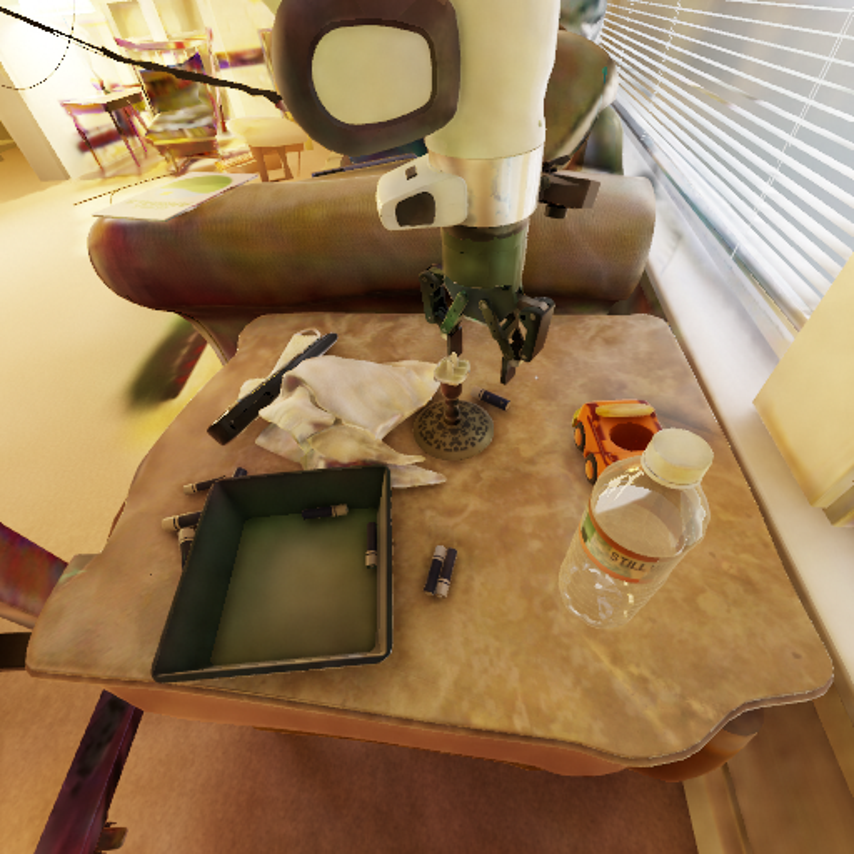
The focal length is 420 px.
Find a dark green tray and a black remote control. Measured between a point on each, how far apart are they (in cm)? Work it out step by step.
Dark green tray: at (302, 607), depth ≈ 36.0 cm
Black remote control: at (221, 434), depth ≈ 45.1 cm
Offset across the image ≈ 18.8 cm
Depth offset = 45.1 − 36.0 = 9.1 cm
Distance = √(offset across the image² + depth offset²) = √(18.8² + 9.1²) = 20.9 cm
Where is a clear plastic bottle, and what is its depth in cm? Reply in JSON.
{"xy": [599, 579], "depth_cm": 27.9}
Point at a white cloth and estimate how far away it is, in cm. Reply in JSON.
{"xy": [374, 386], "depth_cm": 47.7}
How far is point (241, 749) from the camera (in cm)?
76.6
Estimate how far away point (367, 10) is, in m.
0.218
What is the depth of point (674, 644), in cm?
32.6
